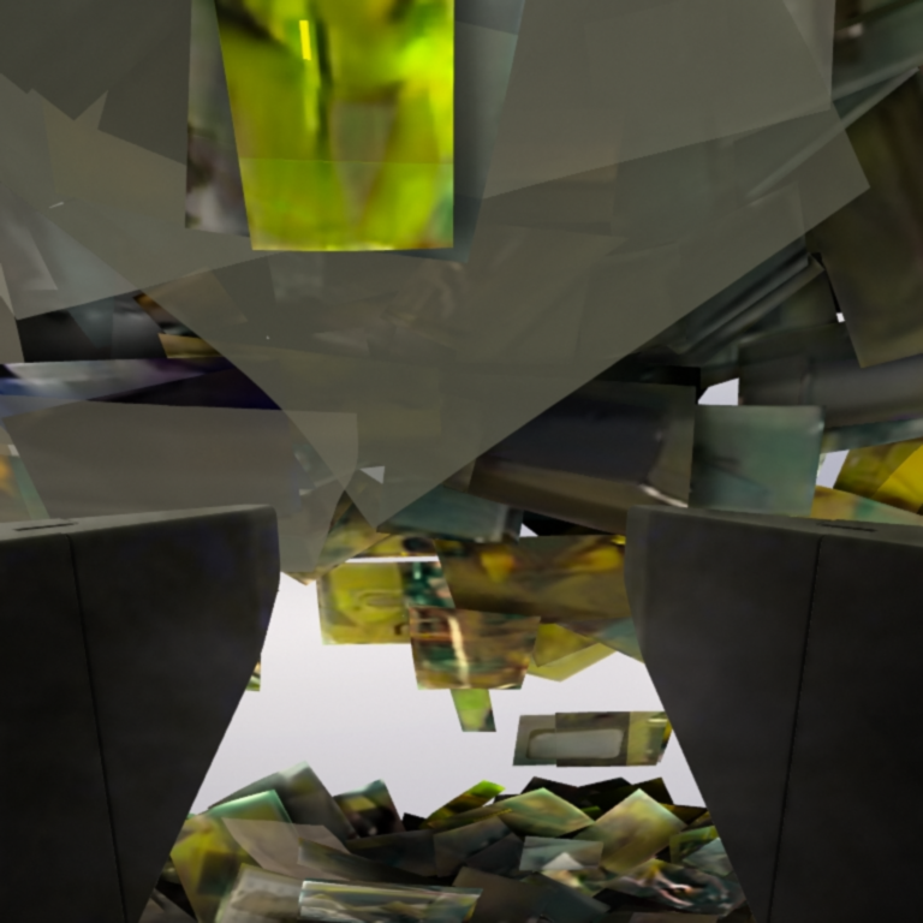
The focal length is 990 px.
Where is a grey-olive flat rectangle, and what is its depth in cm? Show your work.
Pixel: (576, 733)
Edges: (515, 740), (669, 738)
Size in pixels = sqrt((669 - 515)**2 + (740 - 738)**2) = 154 px
Real size ~ 4.3 cm
Distance = focal length * real size / size in pixels = 990 * 4.3 / 154 = 27.6 cm
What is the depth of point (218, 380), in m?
0.159
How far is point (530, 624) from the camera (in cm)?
20.8
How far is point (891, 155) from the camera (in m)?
0.151
